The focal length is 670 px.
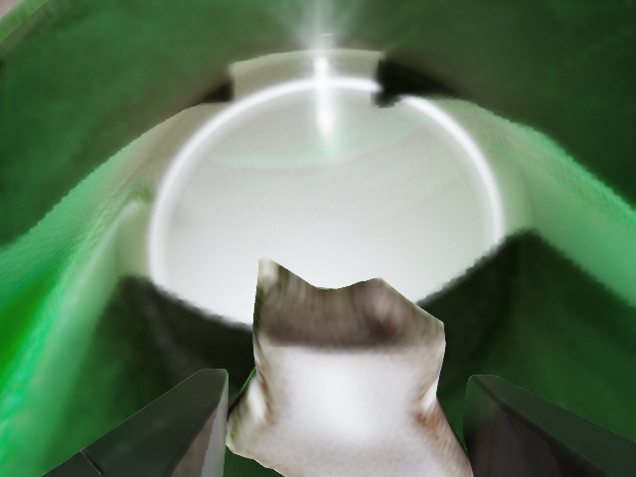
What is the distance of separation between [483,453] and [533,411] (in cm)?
1.3

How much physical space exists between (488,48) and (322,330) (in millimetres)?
81

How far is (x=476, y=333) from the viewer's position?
205mm

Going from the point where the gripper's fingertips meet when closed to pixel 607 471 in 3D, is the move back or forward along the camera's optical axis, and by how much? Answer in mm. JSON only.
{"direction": "back", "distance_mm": 37}

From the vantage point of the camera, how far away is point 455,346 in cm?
20.7

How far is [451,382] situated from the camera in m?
0.206

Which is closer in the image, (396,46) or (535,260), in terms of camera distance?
(396,46)

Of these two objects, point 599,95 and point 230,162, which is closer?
point 599,95

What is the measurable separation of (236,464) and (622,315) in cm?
10.8

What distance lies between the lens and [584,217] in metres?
0.167

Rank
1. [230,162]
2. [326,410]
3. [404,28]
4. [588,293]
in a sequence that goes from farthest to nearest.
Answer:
[230,162] > [588,293] > [404,28] > [326,410]

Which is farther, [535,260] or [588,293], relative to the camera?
[535,260]

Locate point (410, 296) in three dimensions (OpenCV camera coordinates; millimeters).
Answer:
(28, 17, 203)

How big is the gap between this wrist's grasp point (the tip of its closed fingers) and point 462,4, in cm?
7.6

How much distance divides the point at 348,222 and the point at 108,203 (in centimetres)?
6.7

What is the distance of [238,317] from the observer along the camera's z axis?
0.659 feet

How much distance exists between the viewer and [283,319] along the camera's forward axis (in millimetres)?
95

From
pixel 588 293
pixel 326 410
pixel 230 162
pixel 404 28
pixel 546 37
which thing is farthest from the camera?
pixel 230 162

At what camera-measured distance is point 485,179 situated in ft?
0.644

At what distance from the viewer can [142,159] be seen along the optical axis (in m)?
0.180

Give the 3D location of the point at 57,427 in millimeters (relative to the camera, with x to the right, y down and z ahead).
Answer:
(-55, 40, 143)

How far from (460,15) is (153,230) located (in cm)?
10.6

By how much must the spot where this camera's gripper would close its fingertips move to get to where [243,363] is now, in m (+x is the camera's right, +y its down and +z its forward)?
(-0.026, 0.011, 0.097)

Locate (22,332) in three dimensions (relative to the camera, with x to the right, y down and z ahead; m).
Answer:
(-0.059, 0.019, 0.135)

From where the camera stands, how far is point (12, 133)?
0.345ft

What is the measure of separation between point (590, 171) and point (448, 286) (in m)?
0.060

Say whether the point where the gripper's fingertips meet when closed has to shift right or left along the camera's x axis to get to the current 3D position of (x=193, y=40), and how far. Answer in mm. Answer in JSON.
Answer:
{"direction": "left", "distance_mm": 27}
